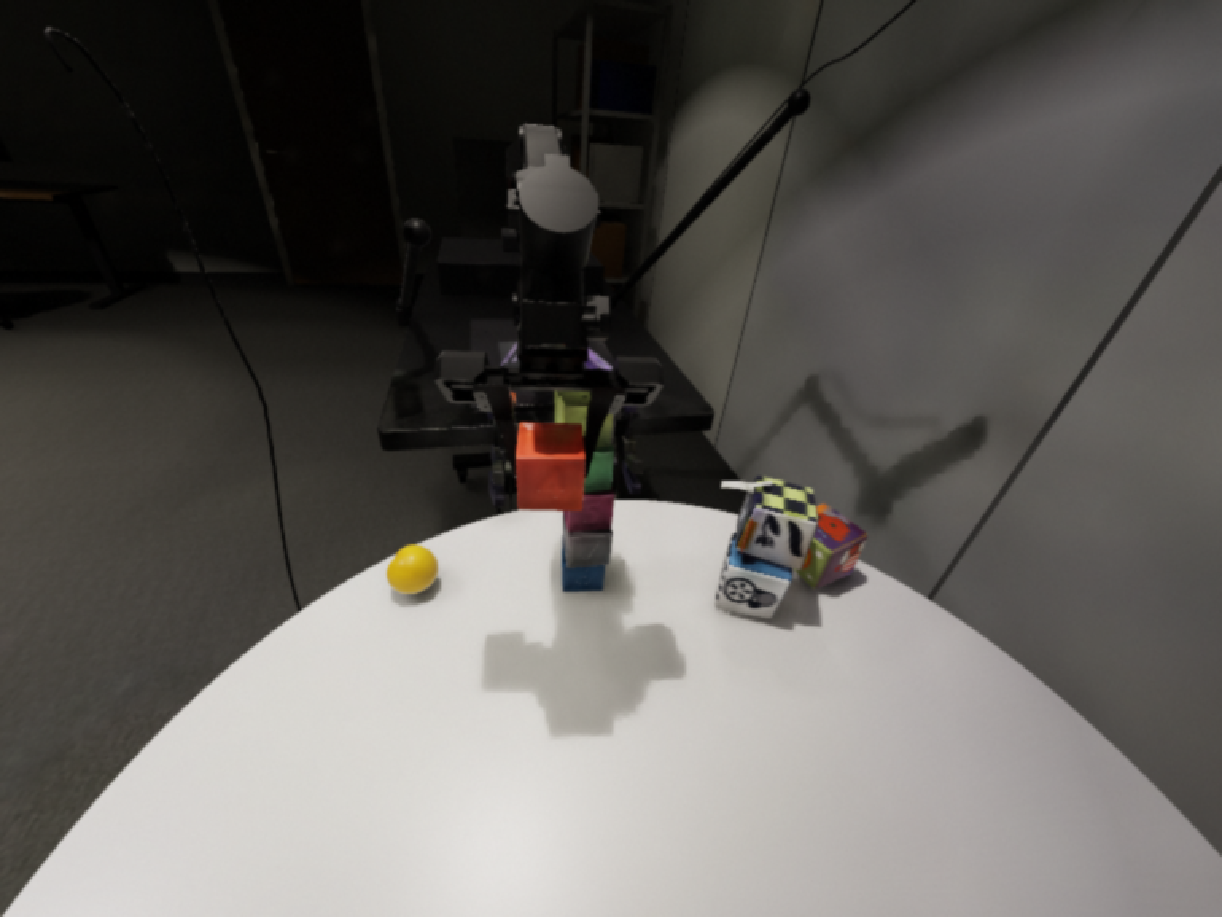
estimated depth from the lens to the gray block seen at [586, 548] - 572 millimetres.
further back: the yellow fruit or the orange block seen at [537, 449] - The yellow fruit.
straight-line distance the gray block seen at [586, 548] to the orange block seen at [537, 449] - 233 millimetres.
